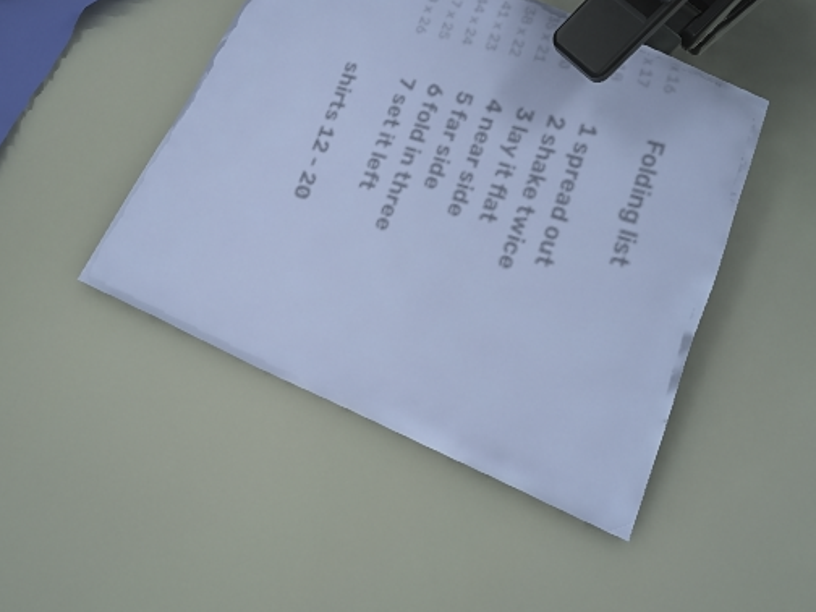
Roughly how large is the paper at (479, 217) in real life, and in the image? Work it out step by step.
Physical span ≈ 20.6 cm
Edge pixels: (196, 85), (699, 321)
Span in the image = √((699 - 196)² + (321 - 85)²) = 556 px
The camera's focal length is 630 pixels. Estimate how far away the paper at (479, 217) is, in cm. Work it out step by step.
Depth = focal length × physical span / span in the image = 630 × 20.6 / 556 = 23.3 cm
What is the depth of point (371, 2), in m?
0.25
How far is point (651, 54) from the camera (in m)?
0.23
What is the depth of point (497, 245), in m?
0.22
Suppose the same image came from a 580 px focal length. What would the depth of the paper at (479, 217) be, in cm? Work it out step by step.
Depth = focal length × physical span / span in the image = 580 × 20.6 / 556 = 21.5 cm
